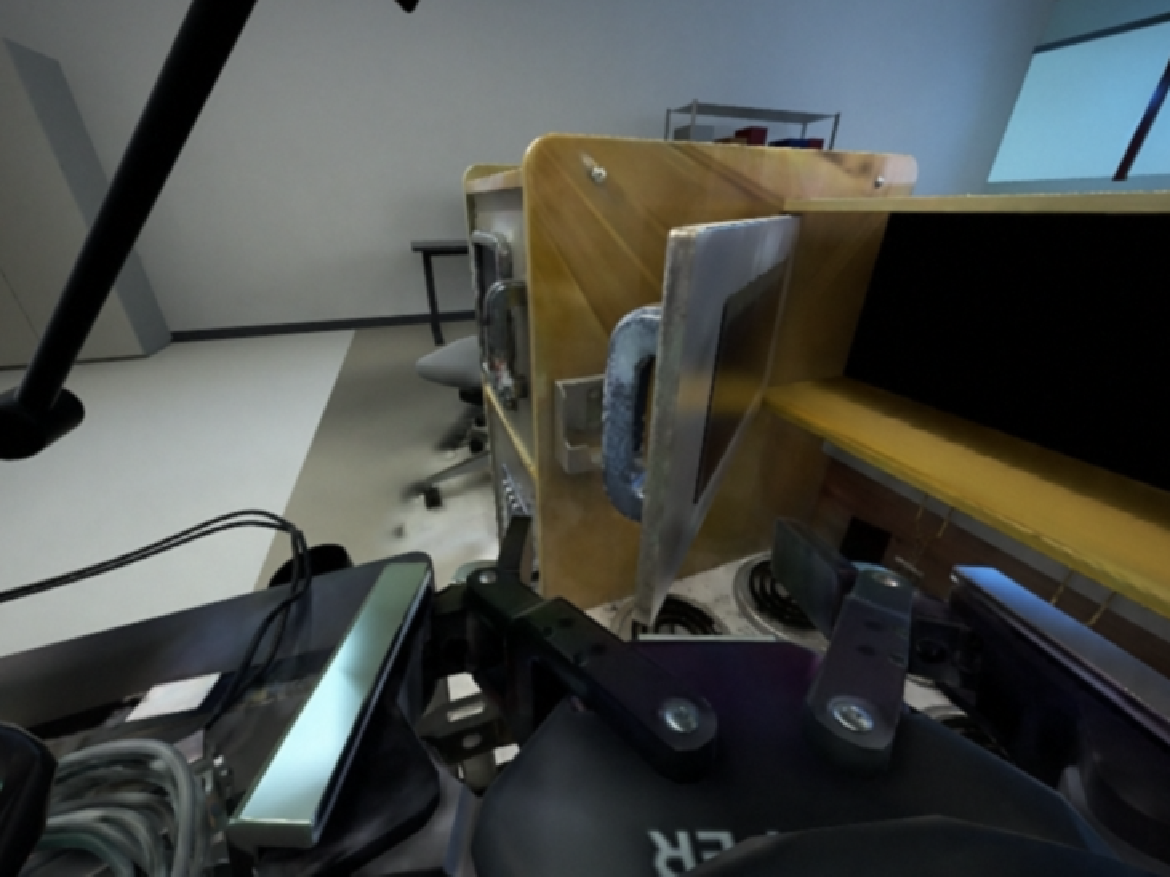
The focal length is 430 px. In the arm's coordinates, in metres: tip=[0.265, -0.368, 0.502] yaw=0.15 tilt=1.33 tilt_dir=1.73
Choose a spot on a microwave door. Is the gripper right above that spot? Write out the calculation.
Microwave door: pixel (706, 420)
Spot straight below the gripper: below the image
Gap right in the image ≈ 0.035 m
Gap up in the image ≈ 0.052 m
Image right, in the arm's axes = (cos(yaw), sin(yaw)) = (cos(0.15), sin(0.15)) = (0.989, 0.149)
Image up, in the arm's axes = (-sin(yaw), cos(yaw)) = (-0.149, 0.989)
Move = gap right × image right + gap up × image up = 0.035 × (0.989, 0.149) + 0.052 × (-0.149, 0.989) = (0.027, 0.057) m
Goal = tip + move = (0.265, -0.368) + (0.027, 0.057) = (0.292, -0.311) m
Length of the move = √(0.027² + 0.057²) = 0.063 m
Lined up (within 0.02 m)? 0.063 ≥ 0.02, so no
